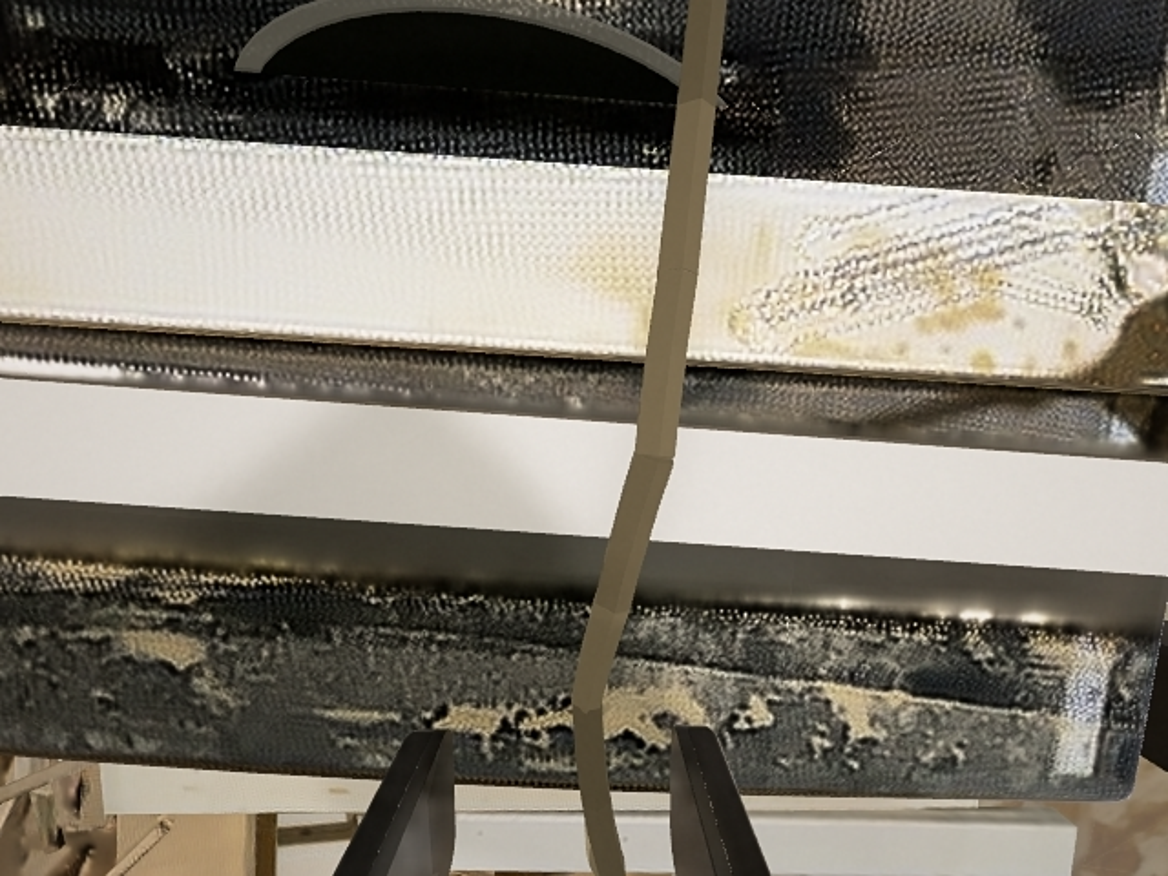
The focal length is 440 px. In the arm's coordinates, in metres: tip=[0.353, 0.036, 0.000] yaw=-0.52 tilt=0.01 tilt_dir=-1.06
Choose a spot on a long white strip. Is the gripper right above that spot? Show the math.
Long white strip: pixel (402, 457)
Spot straight below the gripper: (571, 584)
Gap right in the picture ≈ -0.042 m
Gap up in the picture ≈ 0.045 m
Picture right, in the arm's axes = (cos(yaw), sin(yaw)) = (cos(-0.52), sin(-0.52)) = (0.868, -0.497)
Picture up, in the arm's axes = (-sin(yaw), cos(yaw)) = (0.497, 0.868)
Move = gap right · picture right + gap up · picture up = -0.042 · (0.868, -0.497) + 0.045 · (0.497, 0.868) = (-0.014, 0.060) m
Target = tip + move = (0.353, 0.036) + (-0.014, 0.060) = (0.339, 0.096) m
Length of the move = √((-0.014)² + 0.060²) = 0.062 m
Lined up (within 0.02 m)? 0.062 ≥ 0.02, so no
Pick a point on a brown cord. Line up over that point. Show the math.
Brown cord: pixel (636, 499)
Spot straight below the gripper: (571, 584)
Gap right in the picture ≈ 0.015 m
Gap up in the picture ≈ 0.038 m
Picture right, in the arm's axes = (cos(yaw), sin(yaw)) = (cos(-0.52), sin(-0.52)) = (0.868, -0.497)
Picture up, in the arm's axes = (-sin(yaw), cos(yaw)) = (0.497, 0.868)
Move = gap right · picture right + gap up · picture up = 0.015 · (0.868, -0.497) + 0.038 · (0.497, 0.868) = (0.032, 0.026) m
Target = tip + move = (0.353, 0.036) + (0.032, 0.026) = (0.385, 0.062) m
Length of the move = √(0.032² + 0.026²) = 0.041 m
Lined up before moving (within 0.02 m)? 0.041 ≥ 0.02, so no
